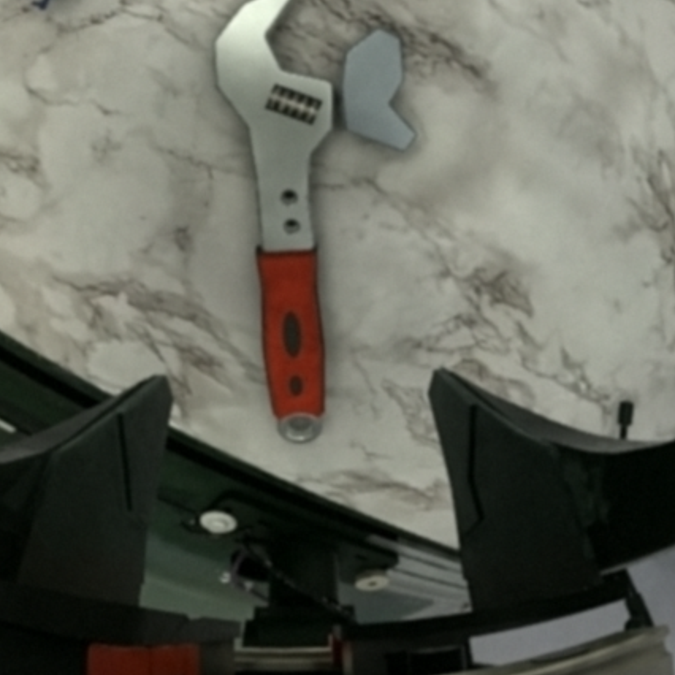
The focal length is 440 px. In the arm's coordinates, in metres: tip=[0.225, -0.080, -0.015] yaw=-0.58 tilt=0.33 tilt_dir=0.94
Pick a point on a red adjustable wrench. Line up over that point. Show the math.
Red adjustable wrench: pixel (282, 132)
Where the gripper would land: (294, 261)
Error right in the image: about -0.003 m
Error up in the image: about 0.061 m
Image right, in the arm's axes = (cos(yaw), sin(yaw)) = (cos(-0.58), sin(-0.58)) = (0.836, -0.548)
Image up, in the arm's axes = (-sin(yaw), cos(yaw)) = (0.548, 0.836)
Move = error right * image right + error up * image up = -0.003 * (0.836, -0.548) + 0.061 * (0.548, 0.836) = (0.031, 0.053) m
Goal = tip + move = (0.225, -0.080) + (0.031, 0.053) = (0.256, -0.027) m
Distance to move = sqrt(0.031^2 + 0.053^2) = 0.061 m
Lined up before moving (within 0.02 m)? 0.061 >= 0.02, so no
